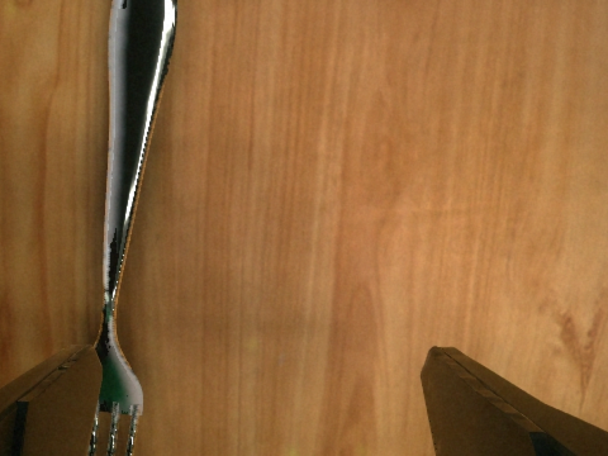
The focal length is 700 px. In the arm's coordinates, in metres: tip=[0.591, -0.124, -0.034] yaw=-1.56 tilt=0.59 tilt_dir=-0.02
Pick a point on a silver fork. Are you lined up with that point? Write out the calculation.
Silver fork: at (129, 39)
Going straight down, the gripper lands at: (258, 269)
Offset right in the image ≈ -0.032 m
Offset up in the image ≈ 0.062 m
Image right, in the arm's axes = (cos(yaw), sin(yaw)) = (cos(-1.56), sin(-1.56)) = (0.011, -1.000)
Image up, in the arm's axes = (-sin(yaw), cos(yaw)) = (1.000, 0.011)
Move = offset right × image right + offset up × image up = -0.032 × (0.011, -1.000) + 0.062 × (1.000, 0.011) = (0.062, 0.033) m
Goal = tip + move = (0.591, -0.124) + (0.062, 0.033) = (0.653, -0.091) m
Distance to move = √(0.062² + 0.033²) = 0.070 m
Lined up (within 0.02 m)? 0.070 ≥ 0.02, so no
